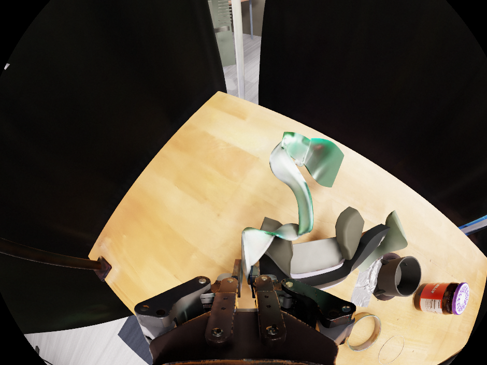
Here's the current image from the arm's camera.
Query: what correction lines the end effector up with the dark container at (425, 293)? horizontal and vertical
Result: right by 383 mm and down by 156 mm
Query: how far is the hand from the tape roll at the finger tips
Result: roughly 282 mm
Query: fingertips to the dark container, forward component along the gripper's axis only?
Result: roughly 48 mm
